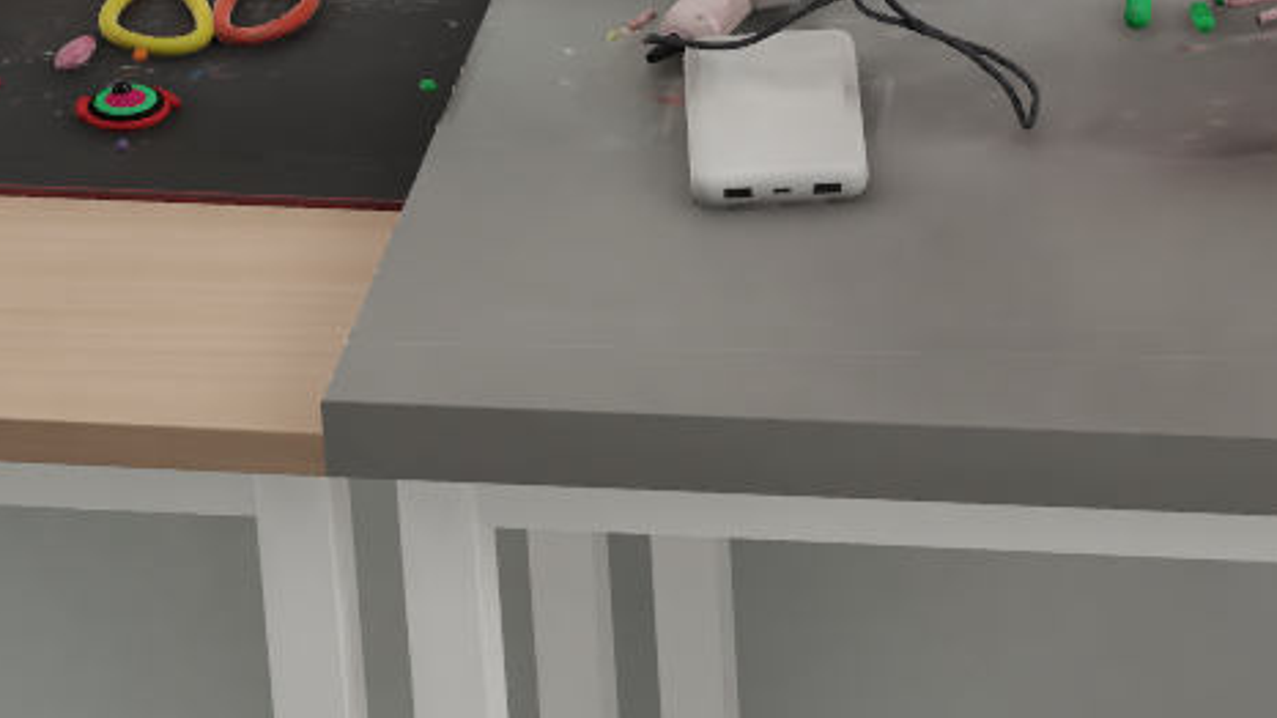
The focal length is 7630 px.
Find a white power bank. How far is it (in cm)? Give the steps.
Location: (796, 149)
Endpoints: (688, 123), (860, 111)
Size in pixels = sqrt((860 - 688)^2 + (123 - 111)^2) = 172 px
Actual size ≈ 7.9 cm
Distance = focal length * actual size / size in pixels = 7630 * 7.9 / 172 = 350.4 cm
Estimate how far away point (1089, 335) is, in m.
3.307
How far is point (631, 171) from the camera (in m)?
3.480
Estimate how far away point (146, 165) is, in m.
3.549
